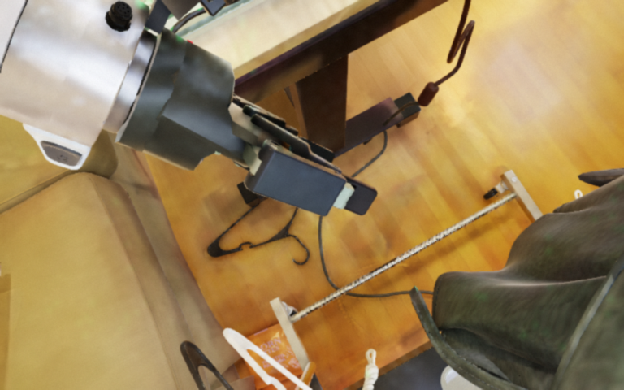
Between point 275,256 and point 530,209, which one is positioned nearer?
point 530,209

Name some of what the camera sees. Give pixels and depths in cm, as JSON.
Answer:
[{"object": "black hanger", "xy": [197, 358], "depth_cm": 51.6}, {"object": "white hanger", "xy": [240, 345], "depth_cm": 48.8}, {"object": "beige rope", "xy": [372, 376], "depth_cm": 47.6}, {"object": "clothing rack", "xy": [531, 212], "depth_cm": 103.8}]

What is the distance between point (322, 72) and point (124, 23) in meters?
0.51

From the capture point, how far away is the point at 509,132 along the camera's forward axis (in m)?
1.20

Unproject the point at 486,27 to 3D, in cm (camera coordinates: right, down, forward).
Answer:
(55.3, -53.3, 127.6)

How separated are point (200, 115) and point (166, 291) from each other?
702 mm

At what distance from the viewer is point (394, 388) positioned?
0.68 meters

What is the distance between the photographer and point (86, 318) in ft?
2.44

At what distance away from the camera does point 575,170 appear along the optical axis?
3.823ft

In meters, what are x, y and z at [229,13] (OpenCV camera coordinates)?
(-0.106, -0.234, 0.519)

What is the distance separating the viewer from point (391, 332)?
112.1cm

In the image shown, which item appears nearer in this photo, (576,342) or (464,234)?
(576,342)

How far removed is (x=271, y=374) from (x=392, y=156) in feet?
2.34

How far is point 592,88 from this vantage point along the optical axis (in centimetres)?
120.8

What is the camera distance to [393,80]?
4.158 feet

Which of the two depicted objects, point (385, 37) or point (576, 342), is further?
point (385, 37)

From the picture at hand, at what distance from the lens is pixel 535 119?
1.21 meters

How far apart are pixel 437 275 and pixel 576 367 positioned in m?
0.92
